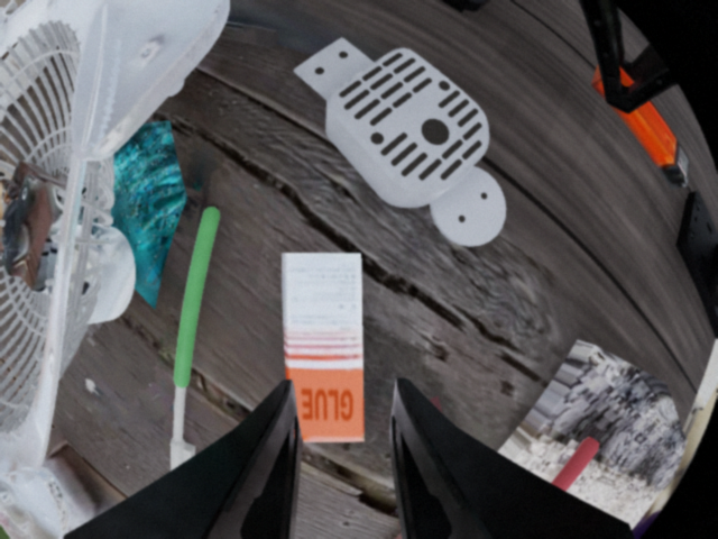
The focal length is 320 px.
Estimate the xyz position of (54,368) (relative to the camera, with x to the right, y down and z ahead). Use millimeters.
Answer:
(-73, 24, 48)

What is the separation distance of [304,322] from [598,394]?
0.201 m

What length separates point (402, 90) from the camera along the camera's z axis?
13.4 cm

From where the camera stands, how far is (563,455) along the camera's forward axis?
0.160 meters

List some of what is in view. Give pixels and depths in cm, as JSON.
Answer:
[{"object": "red handled screwdriver", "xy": [571, 472], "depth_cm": 15.0}, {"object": "orange lighter", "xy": [661, 151], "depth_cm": 9.9}, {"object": "white vented cover", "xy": [389, 116], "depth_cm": 13.3}, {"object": "white fan grille", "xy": [111, 79], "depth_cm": 5.6}]

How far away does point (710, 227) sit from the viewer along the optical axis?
0.175 m

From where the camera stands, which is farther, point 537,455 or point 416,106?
point 537,455

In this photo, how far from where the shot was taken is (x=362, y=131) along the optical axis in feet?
0.435

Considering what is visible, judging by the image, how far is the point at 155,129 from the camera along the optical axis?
149mm

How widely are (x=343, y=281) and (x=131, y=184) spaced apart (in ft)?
0.445

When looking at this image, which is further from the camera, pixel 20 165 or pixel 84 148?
pixel 20 165

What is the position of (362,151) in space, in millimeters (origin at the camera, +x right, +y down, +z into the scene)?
(2, -54, 138)

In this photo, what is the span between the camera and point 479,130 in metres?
0.137

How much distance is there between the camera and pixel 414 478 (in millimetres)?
75

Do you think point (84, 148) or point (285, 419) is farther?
point (285, 419)

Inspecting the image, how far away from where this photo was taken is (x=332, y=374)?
14.5cm

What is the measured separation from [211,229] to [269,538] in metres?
0.141
